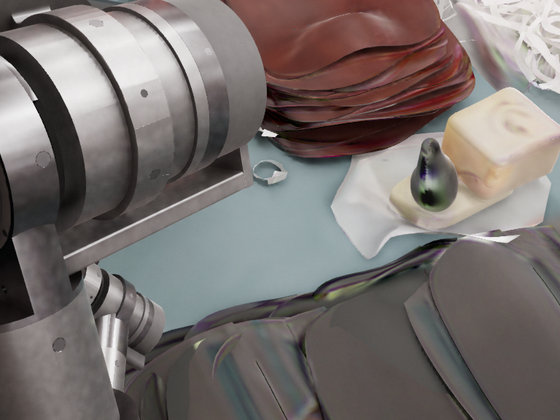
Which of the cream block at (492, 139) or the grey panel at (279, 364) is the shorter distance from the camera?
the grey panel
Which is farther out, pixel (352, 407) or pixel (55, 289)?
pixel (352, 407)
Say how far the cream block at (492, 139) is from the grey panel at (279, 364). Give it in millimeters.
approx. 395 millimetres
